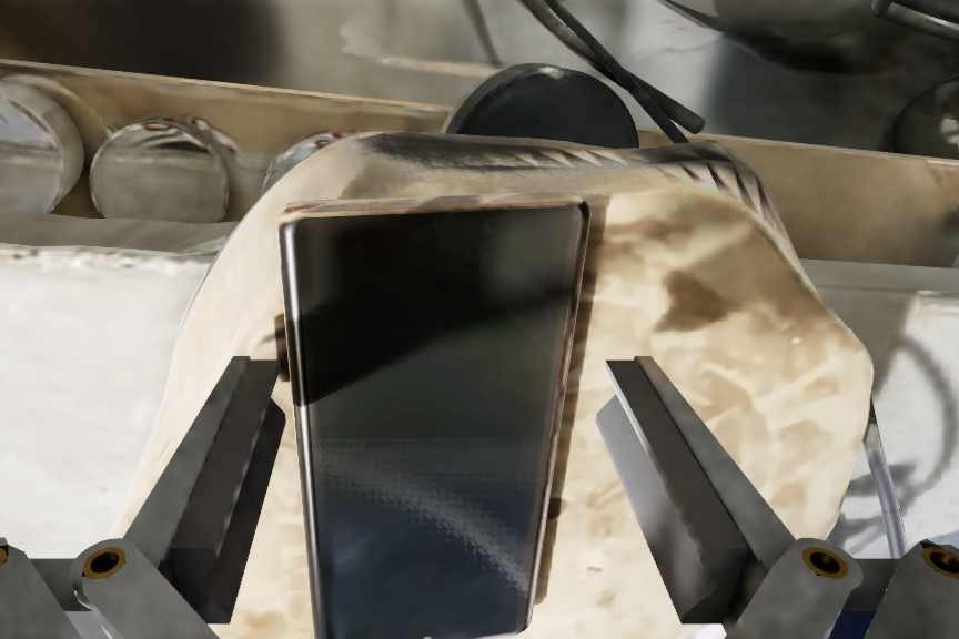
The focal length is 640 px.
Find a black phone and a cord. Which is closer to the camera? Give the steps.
Black phone: at (400, 528), depth ≈ 19.9 cm
Cord: at (872, 435), depth ≈ 25.5 cm
Comparison: 19.9 < 25.5
Closer to the camera: black phone
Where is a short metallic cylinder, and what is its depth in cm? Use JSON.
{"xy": [28, 154], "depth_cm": 34.8}
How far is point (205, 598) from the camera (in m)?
0.114
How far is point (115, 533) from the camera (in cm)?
19.8
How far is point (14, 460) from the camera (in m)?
0.257
